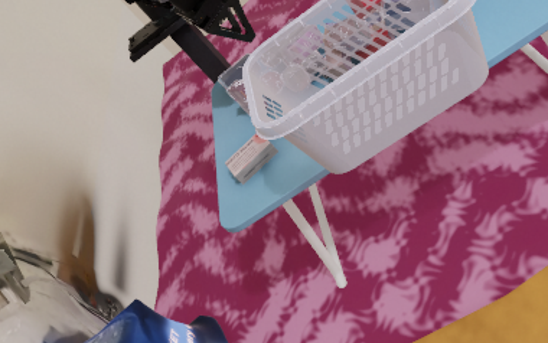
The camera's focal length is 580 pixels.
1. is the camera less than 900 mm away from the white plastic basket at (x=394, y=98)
Yes
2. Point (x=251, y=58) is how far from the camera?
769 mm
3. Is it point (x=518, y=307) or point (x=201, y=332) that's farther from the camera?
Point (x=201, y=332)
